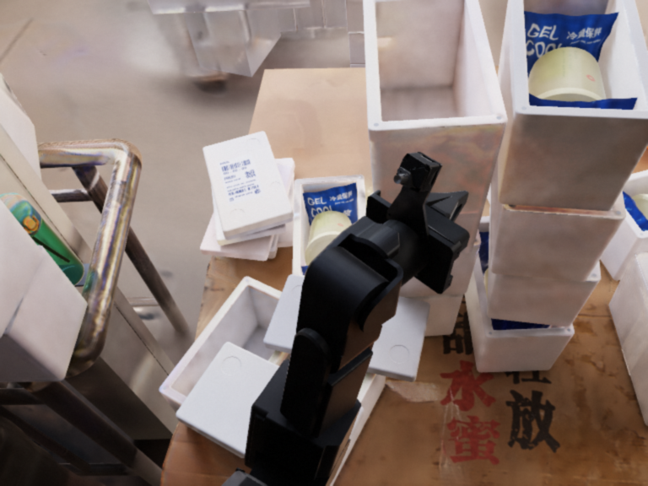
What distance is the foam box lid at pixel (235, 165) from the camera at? ~1251 mm
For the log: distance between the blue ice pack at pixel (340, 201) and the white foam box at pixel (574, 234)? ~554 mm
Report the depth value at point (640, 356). ~1007 mm
